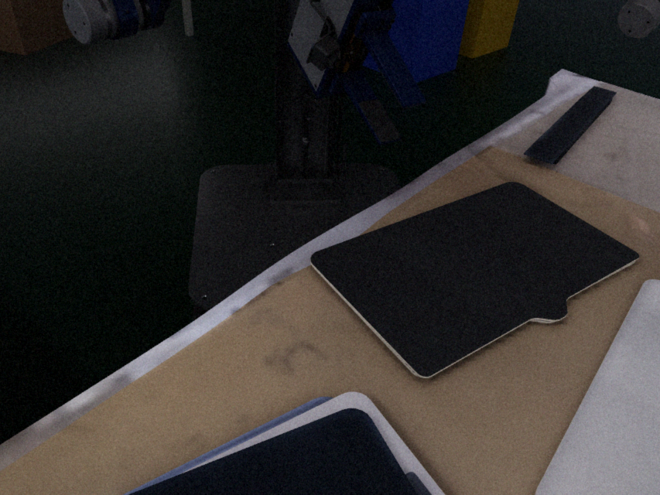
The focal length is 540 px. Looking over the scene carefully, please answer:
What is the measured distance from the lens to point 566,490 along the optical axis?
321mm

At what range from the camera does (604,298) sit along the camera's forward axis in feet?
1.532

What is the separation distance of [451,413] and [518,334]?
4.01 inches

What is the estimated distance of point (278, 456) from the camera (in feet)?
1.043

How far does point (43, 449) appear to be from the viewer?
332 millimetres

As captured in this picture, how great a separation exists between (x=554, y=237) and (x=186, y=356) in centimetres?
36.2

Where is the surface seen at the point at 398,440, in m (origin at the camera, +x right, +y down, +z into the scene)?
(0.043, 0.121, 0.336)

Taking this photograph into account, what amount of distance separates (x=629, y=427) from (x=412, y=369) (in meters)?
0.150

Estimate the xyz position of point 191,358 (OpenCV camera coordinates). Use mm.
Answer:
(-100, 80, 392)

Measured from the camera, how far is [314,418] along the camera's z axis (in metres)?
0.346

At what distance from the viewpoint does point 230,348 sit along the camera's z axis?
401 millimetres

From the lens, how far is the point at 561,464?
13.21 inches

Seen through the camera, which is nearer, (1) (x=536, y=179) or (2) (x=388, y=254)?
(2) (x=388, y=254)

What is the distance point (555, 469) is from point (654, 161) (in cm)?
51.9

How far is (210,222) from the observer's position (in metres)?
1.238

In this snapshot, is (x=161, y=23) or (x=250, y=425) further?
(x=161, y=23)

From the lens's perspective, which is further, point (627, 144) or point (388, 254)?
point (627, 144)
